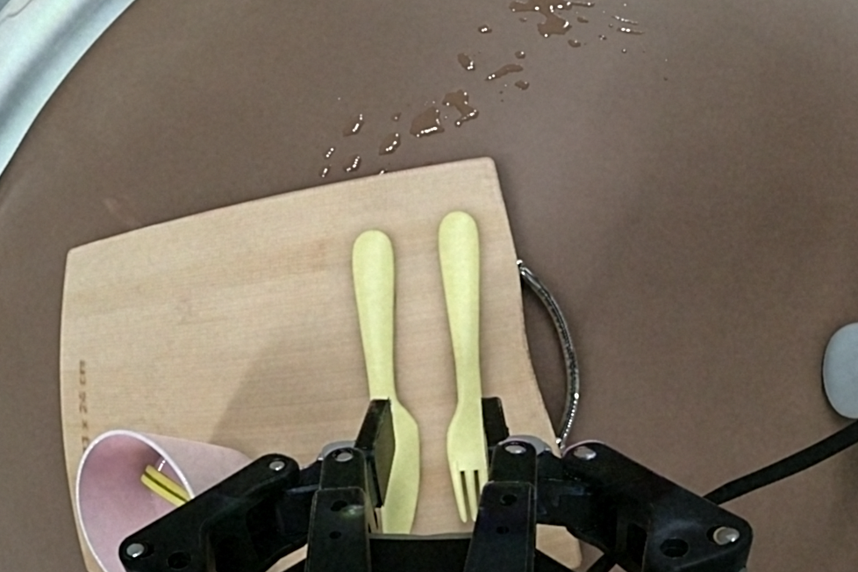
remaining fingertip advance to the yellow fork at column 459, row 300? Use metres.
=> 0.072 meters
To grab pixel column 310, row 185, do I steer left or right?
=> left
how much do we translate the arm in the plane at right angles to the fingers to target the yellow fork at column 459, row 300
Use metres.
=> right: 0.008 meters / up: 0.034 meters
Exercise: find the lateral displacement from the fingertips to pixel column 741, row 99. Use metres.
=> right: 0.245 meters
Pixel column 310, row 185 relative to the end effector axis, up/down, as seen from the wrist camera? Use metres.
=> up: 0.098 meters
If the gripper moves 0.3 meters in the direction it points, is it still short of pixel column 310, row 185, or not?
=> no
